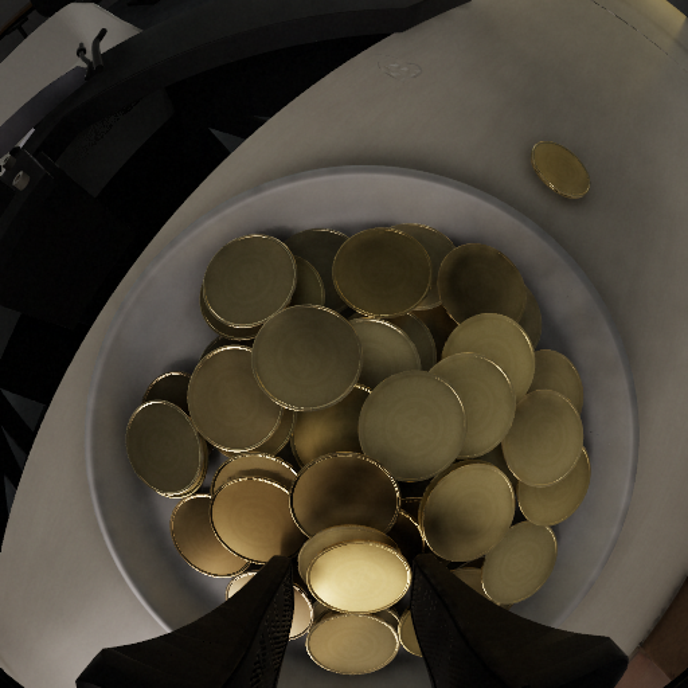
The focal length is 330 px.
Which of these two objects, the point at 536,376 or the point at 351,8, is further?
the point at 351,8

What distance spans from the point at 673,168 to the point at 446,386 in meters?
0.239

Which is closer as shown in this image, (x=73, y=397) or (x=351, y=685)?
(x=351, y=685)

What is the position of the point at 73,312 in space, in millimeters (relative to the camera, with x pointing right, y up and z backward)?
(-193, 23, -184)

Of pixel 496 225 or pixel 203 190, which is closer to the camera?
pixel 496 225

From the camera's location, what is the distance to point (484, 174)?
0.405 feet

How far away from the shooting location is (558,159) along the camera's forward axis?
4.74 inches

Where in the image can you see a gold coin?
(347, 590)

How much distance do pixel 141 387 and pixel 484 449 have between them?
121 millimetres

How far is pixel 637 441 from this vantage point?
3.31 inches

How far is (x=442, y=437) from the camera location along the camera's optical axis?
3.74 inches

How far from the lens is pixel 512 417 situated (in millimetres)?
96

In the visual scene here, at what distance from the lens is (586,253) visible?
11.6cm

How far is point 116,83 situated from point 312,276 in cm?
18.1

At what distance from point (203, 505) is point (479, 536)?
9.3 centimetres

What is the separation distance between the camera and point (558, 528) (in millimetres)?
95

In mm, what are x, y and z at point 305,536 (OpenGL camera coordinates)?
(-12, -61, -93)

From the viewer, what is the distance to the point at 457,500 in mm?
92
